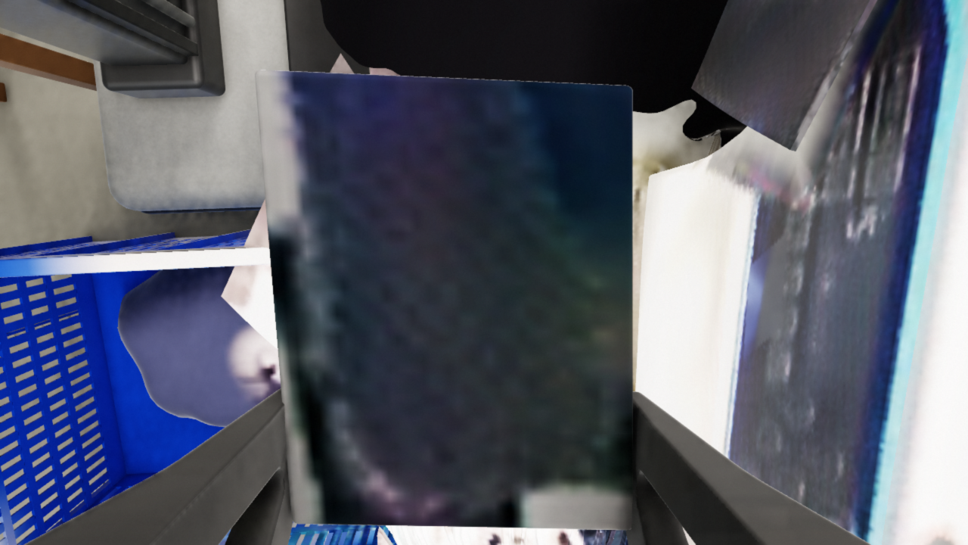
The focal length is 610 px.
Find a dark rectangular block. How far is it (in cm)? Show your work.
Location: (469, 303)
Edge pixels: (443, 78), (443, 526)
Size in the image = 526 - 78 = 448 px
True size ≈ 7.4 cm
Depth = focal length * true size / size in the image = 610 * 7.4 / 448 = 10.1 cm
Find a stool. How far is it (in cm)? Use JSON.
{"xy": [39, 63], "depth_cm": 78.1}
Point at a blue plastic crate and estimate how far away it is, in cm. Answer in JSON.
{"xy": [162, 342], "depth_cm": 89.2}
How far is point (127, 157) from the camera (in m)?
0.868
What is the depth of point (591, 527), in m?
0.104
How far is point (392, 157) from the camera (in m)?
0.095
